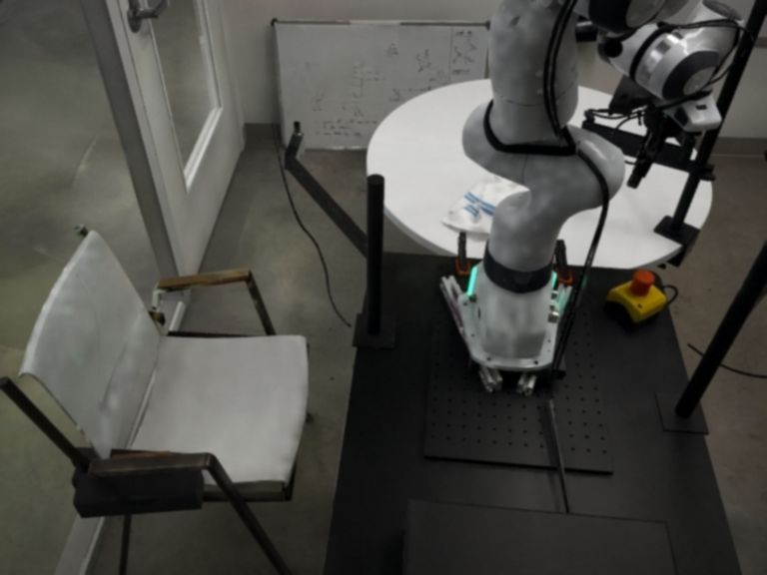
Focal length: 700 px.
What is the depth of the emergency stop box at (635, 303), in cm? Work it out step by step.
Actual size ≈ 9.8 cm
Endpoints: (613, 319), (656, 288)
Size in the image = sqrt((656 - 613)^2 + (319 - 288)^2) = 53 px
Depth = focal length * actual size / size in the image = 700 * 9.8 / 53 = 129.4 cm
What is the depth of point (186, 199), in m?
2.413
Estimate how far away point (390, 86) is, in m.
2.977
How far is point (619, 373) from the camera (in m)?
1.261
